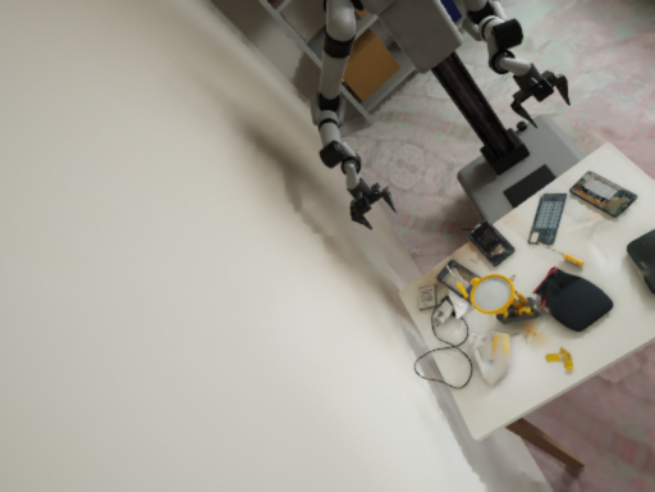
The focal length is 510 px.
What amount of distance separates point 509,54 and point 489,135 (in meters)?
0.84

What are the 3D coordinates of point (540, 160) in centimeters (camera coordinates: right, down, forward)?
(88.5, -35.4, 211.4)

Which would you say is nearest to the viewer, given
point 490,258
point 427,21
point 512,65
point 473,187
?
point 512,65

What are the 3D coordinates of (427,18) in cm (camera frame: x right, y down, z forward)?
(30.5, -68.9, 154.3)

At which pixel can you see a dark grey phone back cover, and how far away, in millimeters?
(552, 219), 1360 millimeters

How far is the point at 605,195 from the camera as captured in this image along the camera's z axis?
4.246ft

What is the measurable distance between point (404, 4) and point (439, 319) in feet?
3.03

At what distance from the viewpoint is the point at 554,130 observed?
2146 mm

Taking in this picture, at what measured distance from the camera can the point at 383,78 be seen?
323.4cm

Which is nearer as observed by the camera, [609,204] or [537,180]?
[609,204]

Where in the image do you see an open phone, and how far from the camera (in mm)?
(592, 188), 1325 mm

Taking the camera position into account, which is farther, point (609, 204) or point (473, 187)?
point (473, 187)

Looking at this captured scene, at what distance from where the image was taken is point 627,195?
125.1 centimetres

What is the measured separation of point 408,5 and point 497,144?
0.81 meters

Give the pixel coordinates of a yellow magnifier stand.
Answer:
[499, 301]

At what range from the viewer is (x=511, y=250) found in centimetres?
138.7

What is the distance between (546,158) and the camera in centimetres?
210.0

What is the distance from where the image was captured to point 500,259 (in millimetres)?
1394

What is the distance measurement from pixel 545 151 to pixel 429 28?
85.8 centimetres

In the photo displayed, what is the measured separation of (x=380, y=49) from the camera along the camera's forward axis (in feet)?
10.19
